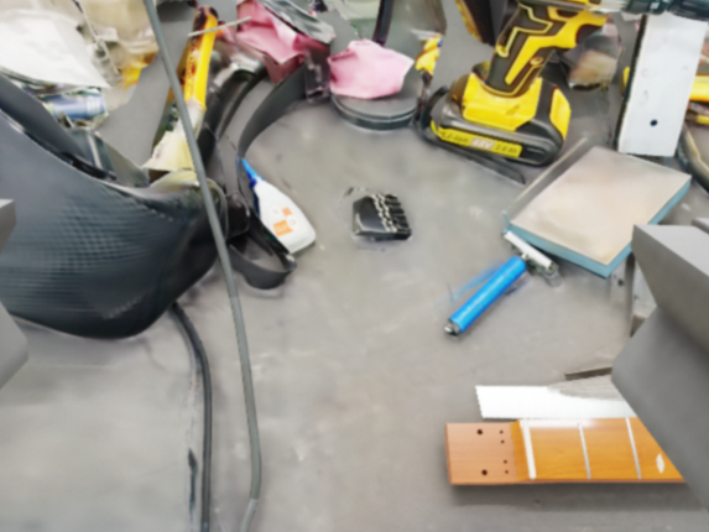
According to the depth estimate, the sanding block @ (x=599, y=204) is 64.1 cm from the camera.
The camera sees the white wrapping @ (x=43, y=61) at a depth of 69.6 cm.
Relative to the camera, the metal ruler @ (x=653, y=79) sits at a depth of 66.2 cm.
